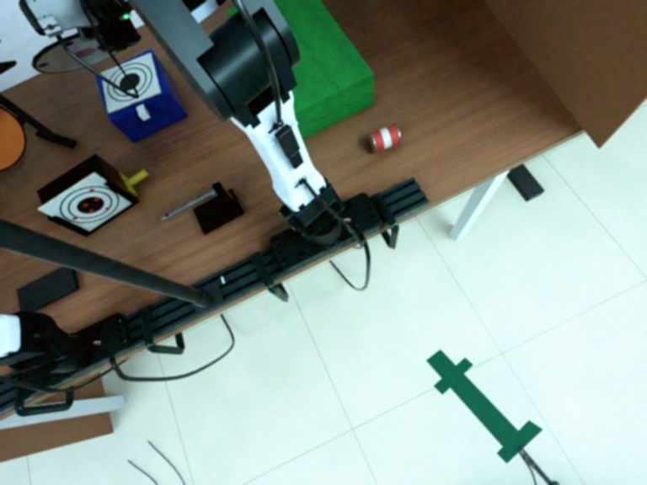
1. Which of the black slab located at (39, 293) or the surface at (272, 339) is the shorter distance from the camera?
the black slab located at (39, 293)
2. What depth would a depth sensor at the camera report for the stand located at (215, 215)?
approximately 739 mm
3. Tell me the distance from the viewpoint to the blue box located at (162, 109).
approximately 794 mm
4. What's the length of the vector from the surface at (360, 172) to the black box located at (59, 188)?
approximately 593 mm
5. Tell me the distance from the camera to the can located at (387, 135).
approximately 710 mm
6. Depth reading at the black box located at (59, 188)?
approximately 704 mm
